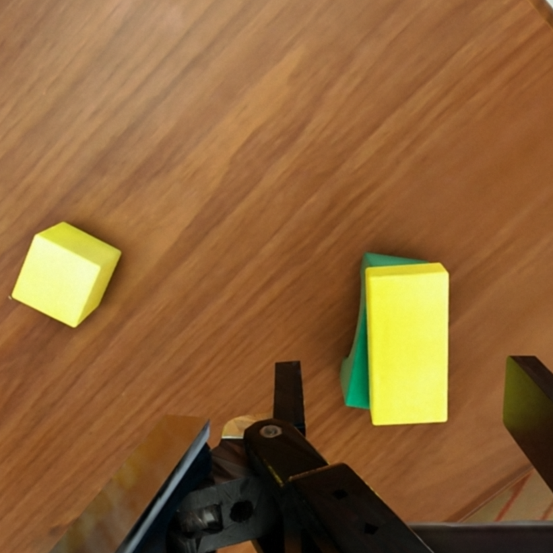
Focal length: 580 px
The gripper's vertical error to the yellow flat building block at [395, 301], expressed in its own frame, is 11 millimeters up.
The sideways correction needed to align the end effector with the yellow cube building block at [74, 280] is 117 millimeters left.
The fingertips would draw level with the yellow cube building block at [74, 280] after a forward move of 61 millimeters.
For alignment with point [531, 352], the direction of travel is right.
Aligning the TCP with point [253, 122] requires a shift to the left.
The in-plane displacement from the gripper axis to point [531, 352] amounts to 78 millimeters right and 26 millimeters down.
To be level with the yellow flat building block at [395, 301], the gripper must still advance 46 millimeters.
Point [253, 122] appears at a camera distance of 237 millimeters.
